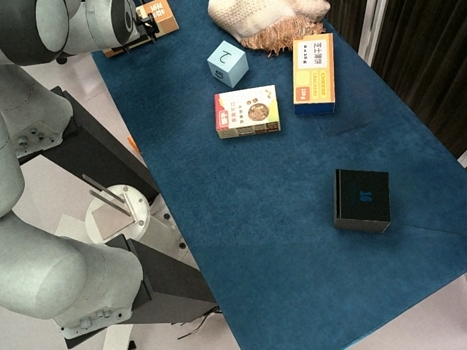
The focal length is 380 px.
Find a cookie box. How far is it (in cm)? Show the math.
Pixel: (247, 114)
Endpoints: (215, 116), (277, 107)
Span in the image = √((277 − 215)² + (116 − 107)²) = 63 px
True span ≈ 14.8 cm
Distance from the camera = focal length × true span ÷ span in the image = 380 × 14.8 ÷ 63 = 89.3 cm
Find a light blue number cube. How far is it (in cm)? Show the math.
Pixel: (231, 57)
Endpoints: (214, 51), (243, 75)
Span in the image = √((243 − 214)² + (75 − 51)²) = 38 px
True span ≈ 9.6 cm
Distance from the camera = focal length × true span ÷ span in the image = 380 × 9.6 ÷ 38 = 96.0 cm
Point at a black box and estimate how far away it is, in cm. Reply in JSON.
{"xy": [365, 194], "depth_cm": 73.3}
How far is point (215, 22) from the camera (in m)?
1.04
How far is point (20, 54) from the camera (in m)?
0.40
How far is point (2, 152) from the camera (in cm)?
42.4
